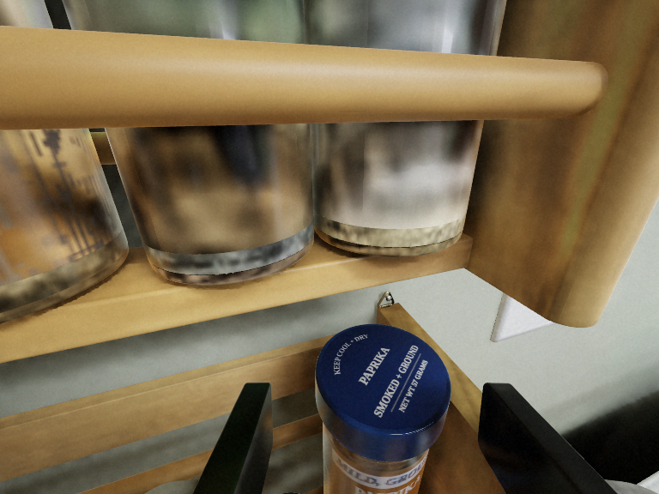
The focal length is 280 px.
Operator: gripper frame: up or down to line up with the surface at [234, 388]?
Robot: Down
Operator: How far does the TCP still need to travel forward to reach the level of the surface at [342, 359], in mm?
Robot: 23 mm
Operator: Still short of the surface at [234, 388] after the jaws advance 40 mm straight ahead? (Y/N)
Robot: Y
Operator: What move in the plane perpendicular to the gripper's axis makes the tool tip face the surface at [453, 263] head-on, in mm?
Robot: Right: 26 mm, then up: 41 mm
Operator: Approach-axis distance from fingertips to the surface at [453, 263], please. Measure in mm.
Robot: 9 mm
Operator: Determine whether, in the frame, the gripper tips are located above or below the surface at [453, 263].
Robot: Below
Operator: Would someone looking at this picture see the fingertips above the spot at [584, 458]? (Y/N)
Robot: Y
